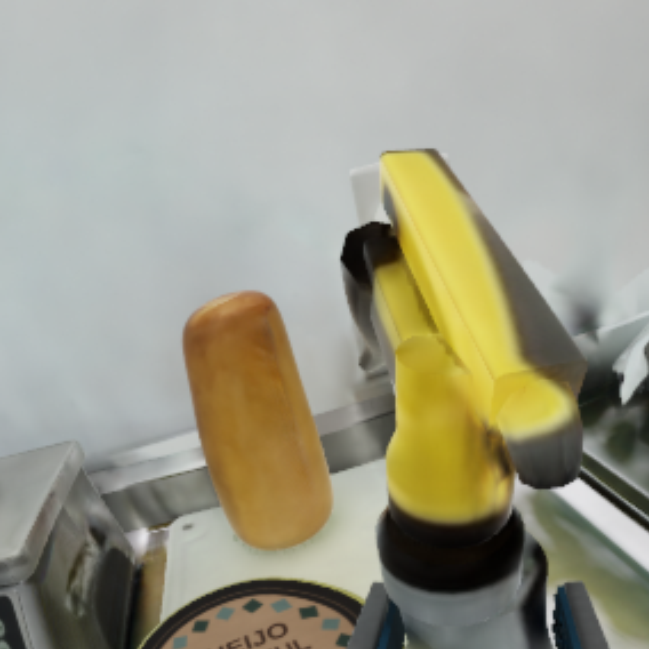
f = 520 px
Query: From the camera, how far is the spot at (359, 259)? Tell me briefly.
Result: From the viewpoint of this photo, the spot at (359, 259) is 124 millimetres away.
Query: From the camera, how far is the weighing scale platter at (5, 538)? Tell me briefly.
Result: From the viewpoint of this photo, the weighing scale platter at (5, 538) is 375 millimetres away.
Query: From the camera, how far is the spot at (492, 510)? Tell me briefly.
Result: From the viewpoint of this photo, the spot at (492, 510) is 91 millimetres away.
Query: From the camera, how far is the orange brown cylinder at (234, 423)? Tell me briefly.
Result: From the viewpoint of this photo, the orange brown cylinder at (234, 423) is 482 millimetres away.
